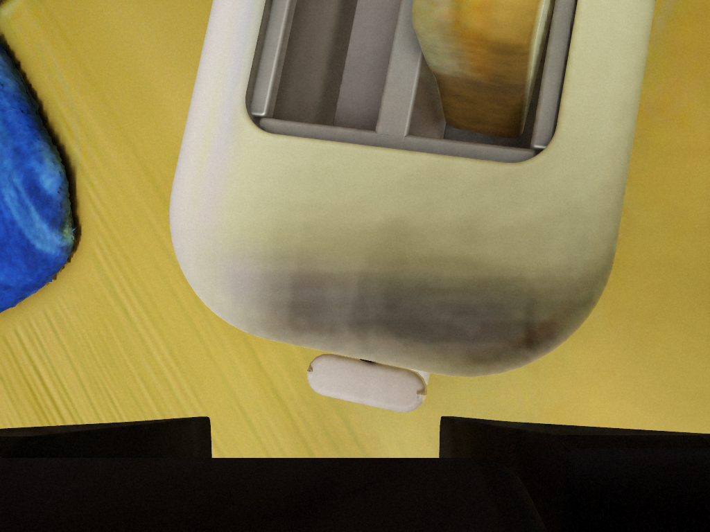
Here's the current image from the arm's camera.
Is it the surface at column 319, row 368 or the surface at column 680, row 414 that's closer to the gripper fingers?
The surface at column 319, row 368 — that one's closer.
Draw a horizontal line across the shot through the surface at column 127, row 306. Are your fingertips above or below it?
The fingertips appear below the surface at column 127, row 306 in the shot.
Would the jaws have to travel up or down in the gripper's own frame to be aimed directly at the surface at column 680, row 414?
Go down.
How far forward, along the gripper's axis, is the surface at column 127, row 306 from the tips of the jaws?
Roughly 23.7 cm ahead of the tips.
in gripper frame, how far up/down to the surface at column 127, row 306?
Move the gripper 2.7 cm down.
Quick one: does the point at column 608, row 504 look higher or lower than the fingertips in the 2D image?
In the 2D image, the point at column 608, row 504 appears lower than the fingertips.
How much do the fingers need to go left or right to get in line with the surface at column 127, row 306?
Estimate: 12.3 cm to the left.
